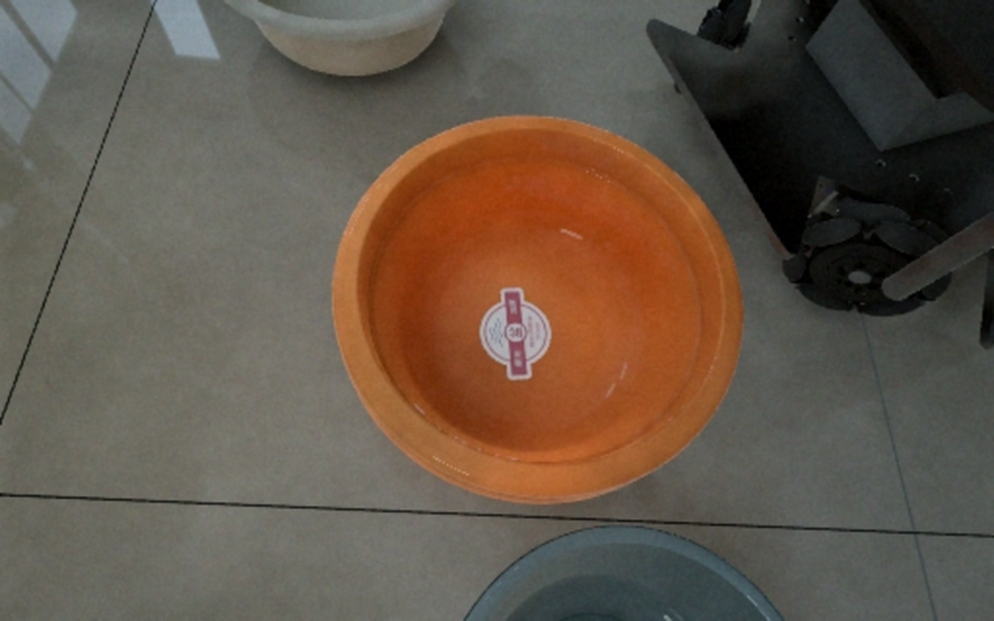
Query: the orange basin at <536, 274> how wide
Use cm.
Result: 29.4 centimeters.
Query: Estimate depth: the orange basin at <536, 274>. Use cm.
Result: 56.0 centimeters.
